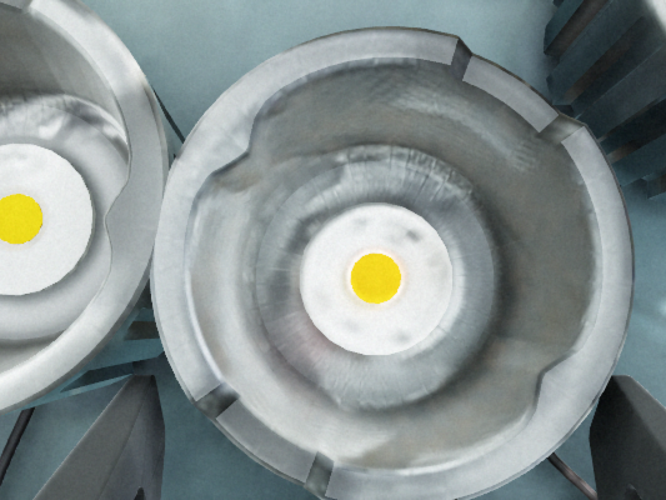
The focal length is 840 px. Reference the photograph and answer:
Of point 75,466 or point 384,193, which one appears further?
point 384,193

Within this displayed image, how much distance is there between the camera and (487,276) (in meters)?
0.140

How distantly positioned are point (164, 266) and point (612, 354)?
0.057 metres

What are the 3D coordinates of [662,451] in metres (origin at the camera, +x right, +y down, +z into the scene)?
(0.038, 0.024, 0.099)

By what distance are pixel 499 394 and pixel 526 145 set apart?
35mm

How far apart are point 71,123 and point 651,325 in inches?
4.41

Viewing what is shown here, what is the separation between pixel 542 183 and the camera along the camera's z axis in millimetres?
117

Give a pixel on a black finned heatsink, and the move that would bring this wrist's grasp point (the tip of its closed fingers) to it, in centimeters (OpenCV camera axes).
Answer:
(445, 194), offset (1.2, -3.1, 1.9)

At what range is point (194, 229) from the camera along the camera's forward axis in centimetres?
10.7

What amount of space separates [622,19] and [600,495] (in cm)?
6.9

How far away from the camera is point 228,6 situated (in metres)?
0.166

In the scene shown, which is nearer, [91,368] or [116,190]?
[91,368]

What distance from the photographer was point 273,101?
108 mm

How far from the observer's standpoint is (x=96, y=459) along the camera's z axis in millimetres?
96

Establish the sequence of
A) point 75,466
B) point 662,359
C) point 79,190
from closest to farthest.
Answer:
1. point 75,466
2. point 79,190
3. point 662,359

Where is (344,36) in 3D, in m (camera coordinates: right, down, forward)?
(0.001, -0.027, 0.108)

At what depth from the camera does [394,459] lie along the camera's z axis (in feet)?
0.356

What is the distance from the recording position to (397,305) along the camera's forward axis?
0.137 m
